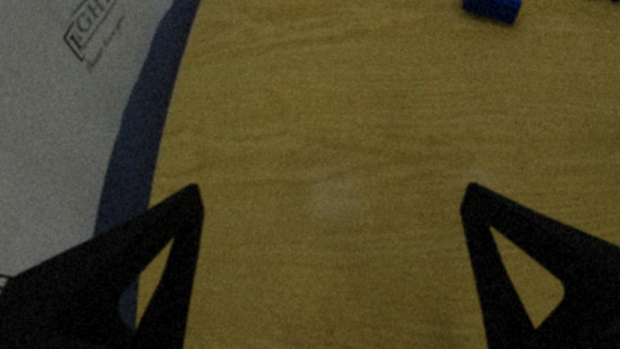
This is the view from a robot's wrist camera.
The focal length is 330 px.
### If the gripper were to line up with the blue toy brick located at (492, 3), would it shift left or right?
right

### What is the lateral distance, with direction, from the gripper tips to the point at (410, 347)? Measure in centimeters.
right: 6.5

### Do we move right or left to line up with the point at (510, 87)?
right

### Which direction, left or right, aligns the end effector with the point at (487, 25)?
right

